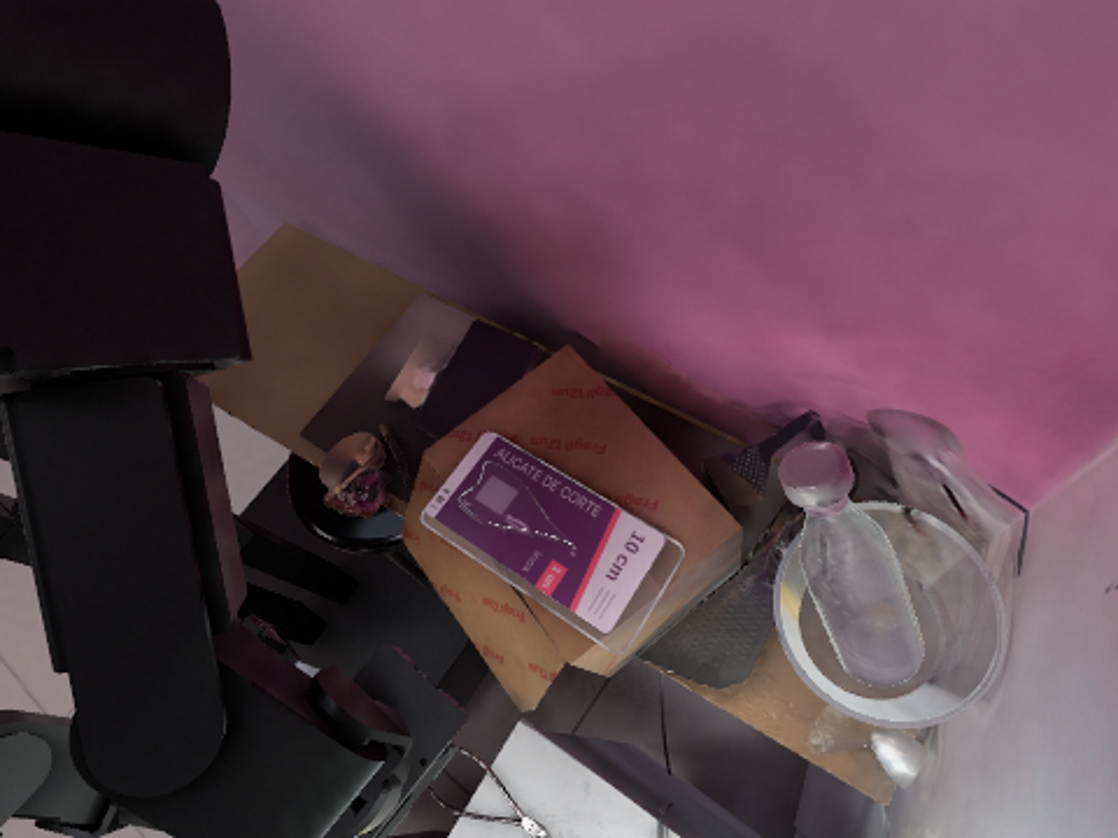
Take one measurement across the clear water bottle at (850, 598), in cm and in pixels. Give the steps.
Actual size ≈ 6.5 cm
Endpoints: (817, 610), (903, 581)
Size in pixels = √((903 − 817)² + (610 − 581)²) = 91 px
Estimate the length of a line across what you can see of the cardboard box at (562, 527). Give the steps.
Actual size ≈ 24.5 cm
Endpoints: (477, 412), (648, 642)
Size in pixels = √((648 − 477)² + (642 − 412)²) = 287 px
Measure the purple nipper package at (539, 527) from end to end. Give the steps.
Actual size ≈ 20.0 cm
Endpoints: (454, 470), (656, 605)
Size in pixels = √((656 − 454)² + (605 − 470)²) = 243 px
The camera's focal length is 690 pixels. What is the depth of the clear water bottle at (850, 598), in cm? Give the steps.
Depth = focal length × actual size ÷ size in pixels = 690 × 6.5 ÷ 91 = 49.3 cm
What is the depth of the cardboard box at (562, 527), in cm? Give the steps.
Depth = focal length × actual size ÷ size in pixels = 690 × 24.5 ÷ 287 = 58.9 cm
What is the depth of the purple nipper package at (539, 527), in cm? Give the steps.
Depth = focal length × actual size ÷ size in pixels = 690 × 20.0 ÷ 243 = 56.8 cm
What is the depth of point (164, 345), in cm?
25.1
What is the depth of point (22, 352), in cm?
21.7
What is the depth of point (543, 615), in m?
0.519
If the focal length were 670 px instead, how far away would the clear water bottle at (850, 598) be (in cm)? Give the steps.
Depth = focal length × actual size ÷ size in pixels = 670 × 6.5 ÷ 91 = 47.9 cm
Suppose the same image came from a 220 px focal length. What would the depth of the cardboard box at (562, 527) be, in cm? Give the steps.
Depth = focal length × actual size ÷ size in pixels = 220 × 24.5 ÷ 287 = 18.8 cm
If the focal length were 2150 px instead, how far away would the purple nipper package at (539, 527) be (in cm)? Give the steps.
Depth = focal length × actual size ÷ size in pixels = 2150 × 20.0 ÷ 243 = 177.0 cm
